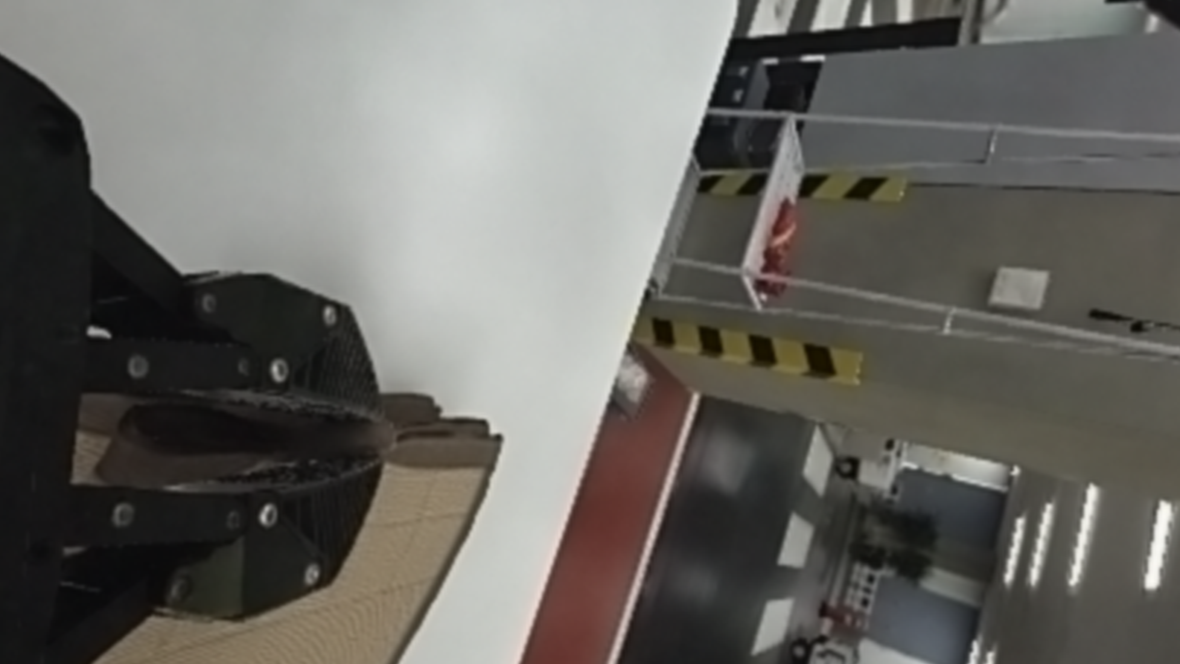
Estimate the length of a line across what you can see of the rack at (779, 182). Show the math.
Actual size ≈ 58.8 cm
Edge pixels: (944, 334), (970, 122)
Apparent size = √((970 − 944)² + (334 − 122)²) = 214 px
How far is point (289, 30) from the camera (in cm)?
23.6
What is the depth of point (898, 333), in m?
1.847
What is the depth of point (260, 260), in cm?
24.6
